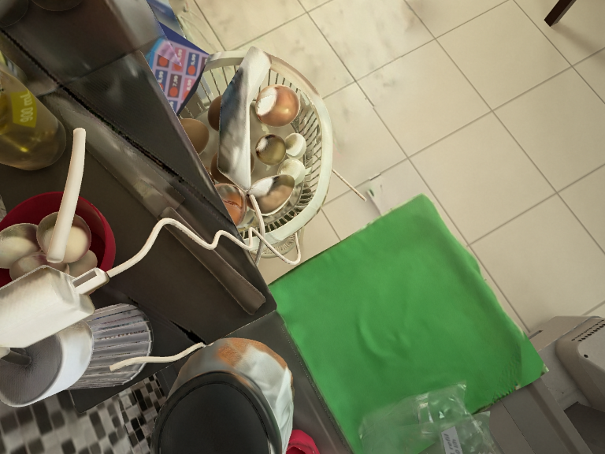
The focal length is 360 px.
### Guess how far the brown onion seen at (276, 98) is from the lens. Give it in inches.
about 22.4 inches

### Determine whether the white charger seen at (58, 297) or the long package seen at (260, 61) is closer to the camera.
the white charger

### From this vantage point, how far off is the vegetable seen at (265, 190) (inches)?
about 20.7 inches

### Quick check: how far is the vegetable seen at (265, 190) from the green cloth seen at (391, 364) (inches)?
about 14.6 inches

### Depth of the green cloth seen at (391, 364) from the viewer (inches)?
about 24.5 inches

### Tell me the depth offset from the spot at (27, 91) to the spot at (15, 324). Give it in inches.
about -7.2 inches

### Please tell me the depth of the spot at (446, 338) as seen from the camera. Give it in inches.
about 24.8 inches

